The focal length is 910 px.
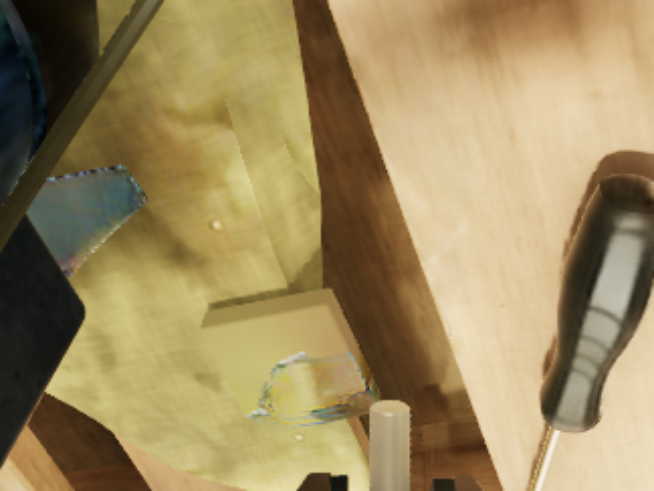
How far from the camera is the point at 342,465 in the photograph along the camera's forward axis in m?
0.375

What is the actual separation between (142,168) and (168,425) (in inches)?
4.83

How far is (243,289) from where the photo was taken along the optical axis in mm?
324

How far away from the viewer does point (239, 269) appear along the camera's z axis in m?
0.319

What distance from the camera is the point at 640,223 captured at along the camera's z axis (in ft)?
0.846

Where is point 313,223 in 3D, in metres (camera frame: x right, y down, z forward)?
(-0.004, -0.008, 0.321)

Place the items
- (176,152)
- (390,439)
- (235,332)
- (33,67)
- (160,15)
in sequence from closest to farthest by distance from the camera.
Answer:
(390,439)
(33,67)
(160,15)
(176,152)
(235,332)

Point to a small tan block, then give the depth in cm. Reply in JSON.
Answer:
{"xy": [261, 364], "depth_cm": 32.9}

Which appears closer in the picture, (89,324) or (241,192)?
(241,192)

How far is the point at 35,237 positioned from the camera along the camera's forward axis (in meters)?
0.258

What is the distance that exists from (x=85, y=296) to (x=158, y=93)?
90 mm

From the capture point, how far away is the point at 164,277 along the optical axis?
0.326m

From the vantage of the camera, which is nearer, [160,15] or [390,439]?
[390,439]

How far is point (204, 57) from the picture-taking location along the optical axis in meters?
0.282

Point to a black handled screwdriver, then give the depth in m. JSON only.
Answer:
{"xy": [612, 289], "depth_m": 0.270}

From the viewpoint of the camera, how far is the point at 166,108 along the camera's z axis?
0.286 meters

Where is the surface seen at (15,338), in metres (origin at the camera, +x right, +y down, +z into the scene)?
(-0.080, 0.024, 0.243)

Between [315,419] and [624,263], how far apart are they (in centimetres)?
13.5

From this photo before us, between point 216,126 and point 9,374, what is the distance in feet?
0.324
